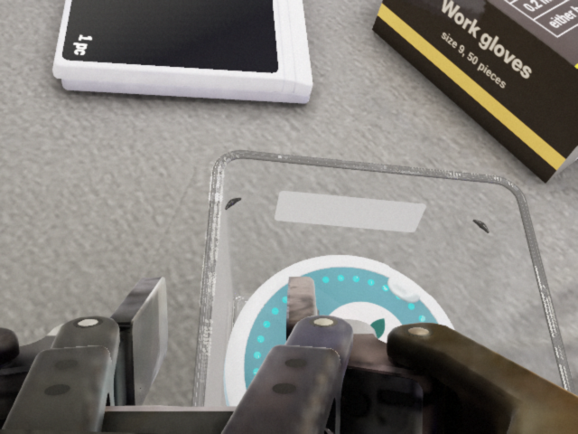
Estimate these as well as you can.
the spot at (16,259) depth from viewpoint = 10.1 inches
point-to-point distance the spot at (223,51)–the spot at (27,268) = 5.4 inches
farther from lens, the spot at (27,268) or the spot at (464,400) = the spot at (27,268)
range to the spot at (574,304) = 11.2 inches
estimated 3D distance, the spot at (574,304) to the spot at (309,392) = 9.0 inches
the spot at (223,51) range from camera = 12.4 inches
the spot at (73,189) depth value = 10.9 inches
